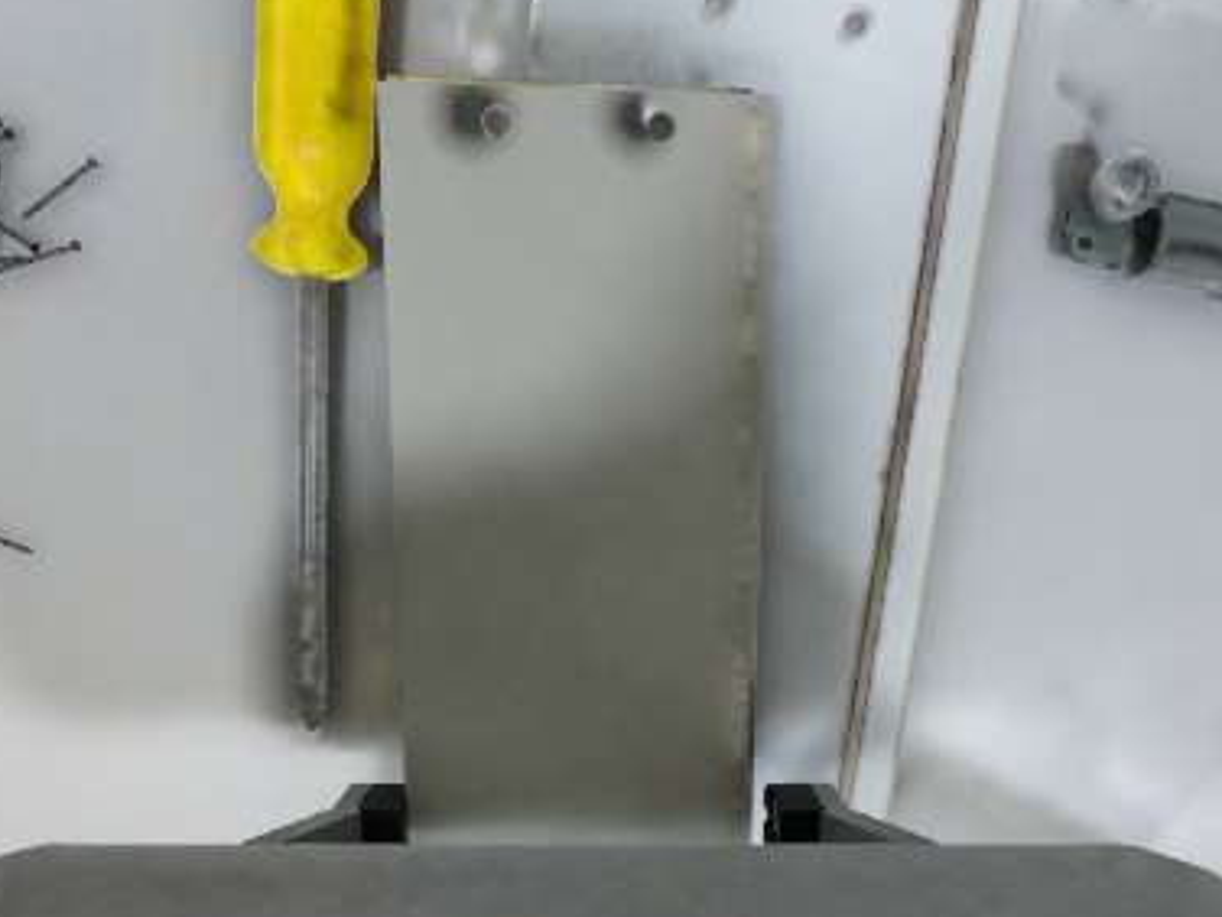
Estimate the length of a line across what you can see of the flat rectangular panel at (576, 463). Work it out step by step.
Actual span ≈ 7.7 cm
Edges: (393, 463), (762, 463)
Apparent span = 762 − 393 = 369 px
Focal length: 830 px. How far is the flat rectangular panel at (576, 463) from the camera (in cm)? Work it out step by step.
Depth = focal length × actual span / apparent span = 830 × 7.7 / 369 = 17.3 cm
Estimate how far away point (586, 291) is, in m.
0.166
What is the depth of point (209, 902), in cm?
11.9
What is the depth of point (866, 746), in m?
0.214
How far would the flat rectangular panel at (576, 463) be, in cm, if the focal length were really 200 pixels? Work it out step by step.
Depth = focal length × actual span / apparent span = 200 × 7.7 / 369 = 4.2 cm
